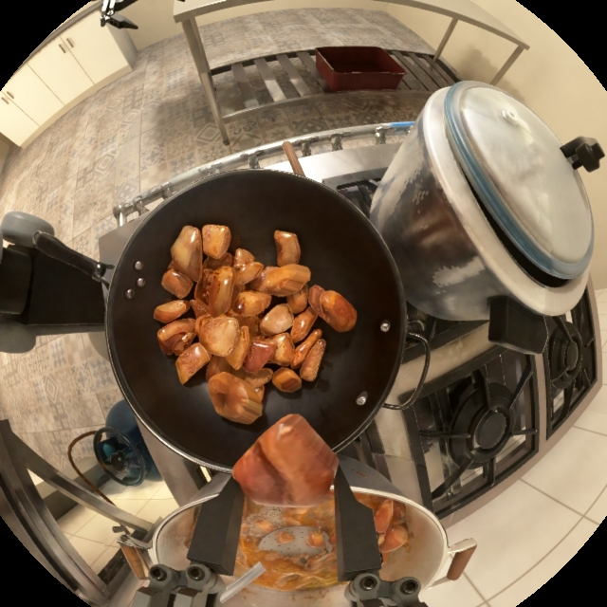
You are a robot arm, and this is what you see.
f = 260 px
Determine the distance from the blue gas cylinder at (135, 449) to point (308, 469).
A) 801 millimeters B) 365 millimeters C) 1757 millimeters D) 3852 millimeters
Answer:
A) 801 millimeters
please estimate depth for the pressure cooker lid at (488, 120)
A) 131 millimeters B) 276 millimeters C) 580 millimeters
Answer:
A) 131 millimeters
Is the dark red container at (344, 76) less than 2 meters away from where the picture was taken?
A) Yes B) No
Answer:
A) Yes
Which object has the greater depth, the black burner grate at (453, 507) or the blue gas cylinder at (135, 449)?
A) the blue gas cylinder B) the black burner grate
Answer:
A) the blue gas cylinder
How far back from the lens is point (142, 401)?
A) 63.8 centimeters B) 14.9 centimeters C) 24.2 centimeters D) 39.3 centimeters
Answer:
C) 24.2 centimeters
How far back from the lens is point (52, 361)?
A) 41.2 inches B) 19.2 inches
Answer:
A) 41.2 inches
